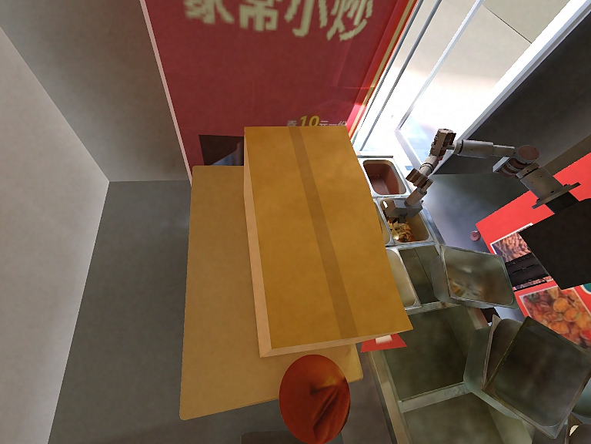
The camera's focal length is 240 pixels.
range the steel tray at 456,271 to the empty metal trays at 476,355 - 16.6 in
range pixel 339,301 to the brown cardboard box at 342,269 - 3.8 in
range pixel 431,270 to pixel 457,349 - 16.9 in
